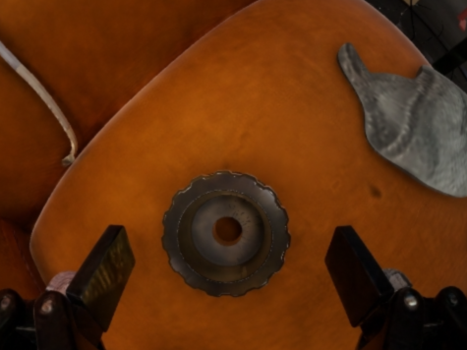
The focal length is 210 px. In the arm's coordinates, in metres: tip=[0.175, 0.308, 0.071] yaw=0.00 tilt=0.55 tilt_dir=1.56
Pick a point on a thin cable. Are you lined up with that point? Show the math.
Thin cable: at (34, 81)
Spot straight below the gripper: (228, 223)
Offset right in the picture ~ -0.105 m
Offset up in the picture ~ 0.073 m
Picture right, in the arm's axes = (cos(yaw), sin(yaw)) = (cos(0.00), sin(0.00)) = (1.000, 0.000)
Picture up, in the arm's axes = (-sin(yaw), cos(yaw)) = (0.000, 1.000)
Move = offset right * picture right + offset up * picture up = -0.105 * (1.000, 0.000) + 0.073 * (0.000, 1.000) = (-0.105, 0.073) m
Target = tip + move = (0.175, 0.308) + (-0.105, 0.073) = (0.070, 0.381) m
Length of the move = sqrt((-0.105)**2 + 0.073**2) = 0.128 m
Lined up (within 0.02 m)? 0.128 >= 0.02, so no
